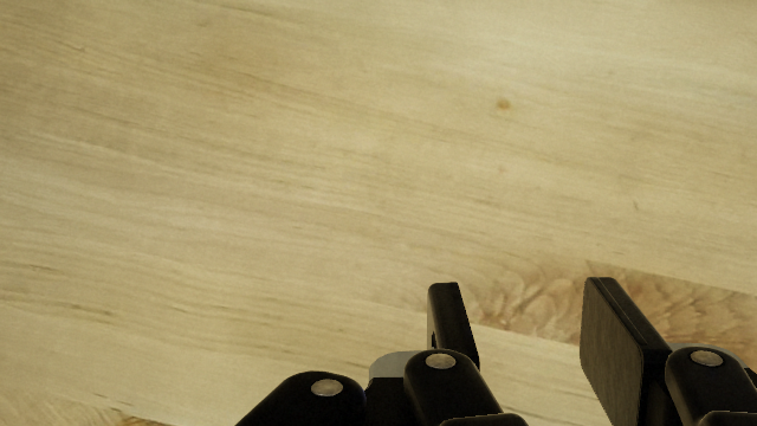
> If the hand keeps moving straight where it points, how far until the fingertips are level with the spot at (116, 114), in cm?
Roughly 22.8 cm ahead of the tips.
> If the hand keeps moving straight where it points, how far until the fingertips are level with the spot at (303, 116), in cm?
Roughly 21.9 cm ahead of the tips.
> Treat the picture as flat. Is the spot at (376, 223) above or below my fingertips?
In the picture, the spot at (376, 223) is above the fingertips.
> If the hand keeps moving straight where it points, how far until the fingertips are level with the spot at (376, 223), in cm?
Roughly 20.4 cm ahead of the tips.
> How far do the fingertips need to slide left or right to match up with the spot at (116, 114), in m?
0.159 m to the left, roughly.
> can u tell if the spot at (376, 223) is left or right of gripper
Left, judging by the image.
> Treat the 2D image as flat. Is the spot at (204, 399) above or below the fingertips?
In the 2D image, the spot at (204, 399) is below the fingertips.
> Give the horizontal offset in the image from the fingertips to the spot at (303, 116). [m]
Maybe 0.065 m to the left.
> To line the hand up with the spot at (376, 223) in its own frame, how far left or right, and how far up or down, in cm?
Move 2.9 cm to the left and 4.4 cm down.
